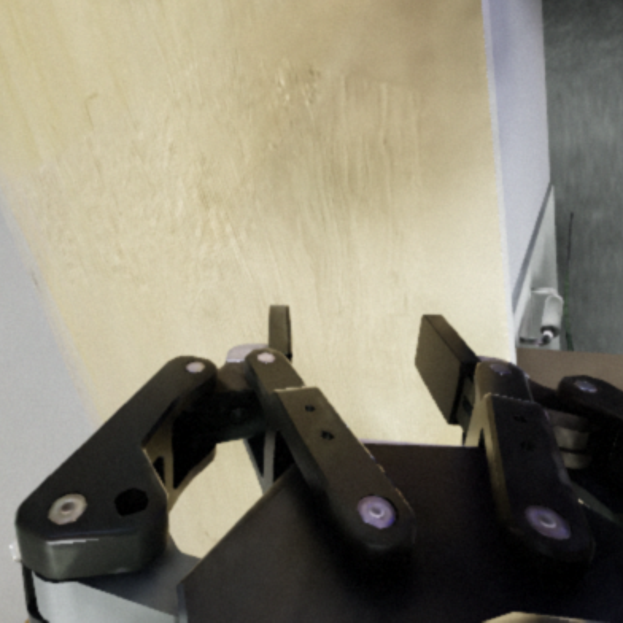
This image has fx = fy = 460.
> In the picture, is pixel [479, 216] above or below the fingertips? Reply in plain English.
In the picture, pixel [479, 216] is above the fingertips.
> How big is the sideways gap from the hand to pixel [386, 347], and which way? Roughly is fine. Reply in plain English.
Probably 7 cm right.
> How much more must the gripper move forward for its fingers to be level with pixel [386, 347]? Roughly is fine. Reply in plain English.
That'd be 21 cm.
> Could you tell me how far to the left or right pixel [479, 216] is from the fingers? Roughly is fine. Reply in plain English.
For pixel [479, 216]: 11 cm right.
